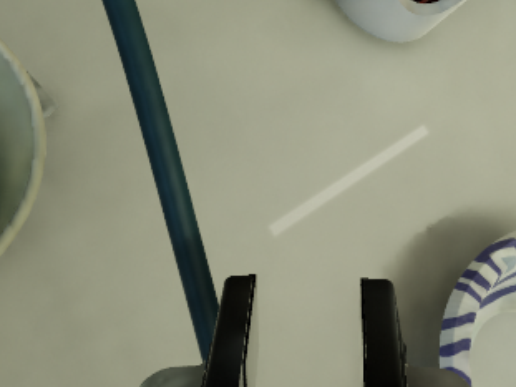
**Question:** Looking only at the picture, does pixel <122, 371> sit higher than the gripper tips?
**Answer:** no

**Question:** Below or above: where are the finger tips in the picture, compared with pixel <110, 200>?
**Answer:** below

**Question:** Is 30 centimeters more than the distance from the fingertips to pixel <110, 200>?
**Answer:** yes

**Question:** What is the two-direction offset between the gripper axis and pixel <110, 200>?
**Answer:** 9.0 centimeters left, then 4.6 centimeters down

